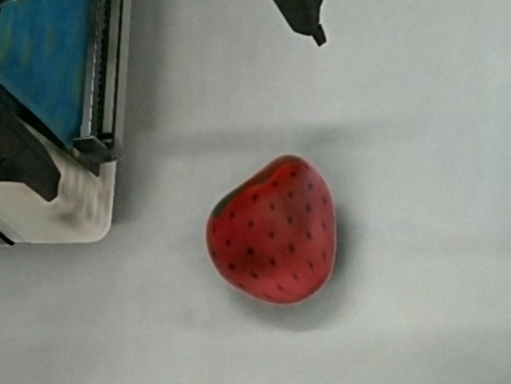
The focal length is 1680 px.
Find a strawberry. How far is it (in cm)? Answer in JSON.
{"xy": [274, 242], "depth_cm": 55.6}
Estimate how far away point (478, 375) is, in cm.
55.6
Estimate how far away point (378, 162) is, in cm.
59.3
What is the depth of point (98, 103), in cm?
57.5
